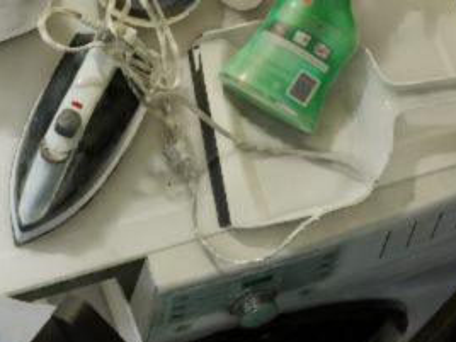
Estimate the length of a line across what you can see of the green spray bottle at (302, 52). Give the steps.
True size ≈ 10.2 cm
Opposite edges: (258, 30), (339, 72)
Size in pixels = √((339 − 258)² + (72 − 30)²) = 91 px
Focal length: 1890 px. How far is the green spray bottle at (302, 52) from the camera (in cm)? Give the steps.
Depth = focal length × true size ÷ size in pixels = 1890 × 10.2 ÷ 91 = 211.8 cm
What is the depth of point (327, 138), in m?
2.132
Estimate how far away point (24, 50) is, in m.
2.157
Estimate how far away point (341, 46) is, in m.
2.095
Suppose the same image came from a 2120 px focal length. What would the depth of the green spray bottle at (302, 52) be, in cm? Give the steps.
Depth = focal length × true size ÷ size in pixels = 2120 × 10.2 ÷ 91 = 237.6 cm
